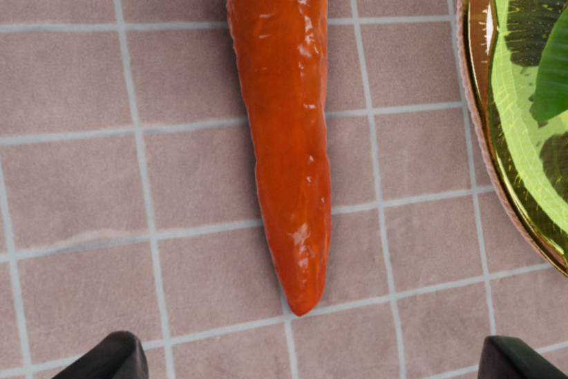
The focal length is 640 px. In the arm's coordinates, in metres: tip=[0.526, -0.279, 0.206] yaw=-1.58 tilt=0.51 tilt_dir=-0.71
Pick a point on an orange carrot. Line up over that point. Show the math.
Orange carrot: at (298, 227)
Where the gripper would land: (199, 304)
Error right in the image ≈ 0.032 m
Error up in the image ≈ 0.029 m
Image right, in the arm's axes = (cos(yaw), sin(yaw)) = (cos(-1.58), sin(-1.58)) = (-0.009, -1.000)
Image up, in the arm's axes = (-sin(yaw), cos(yaw)) = (1.000, -0.009)
Move = error right · image right + error up · image up = 0.032 · (-0.009, -1.000) + 0.029 · (1.000, -0.009) = (0.029, -0.032) m
New position = tip + move = (0.526, -0.279) + (0.029, -0.032) = (0.555, -0.311) m
Distance to move = √(0.029² + (-0.032)²) = 0.043 m
Lined up before the move (within 0.02 m)? 0.043 ≥ 0.02, so no
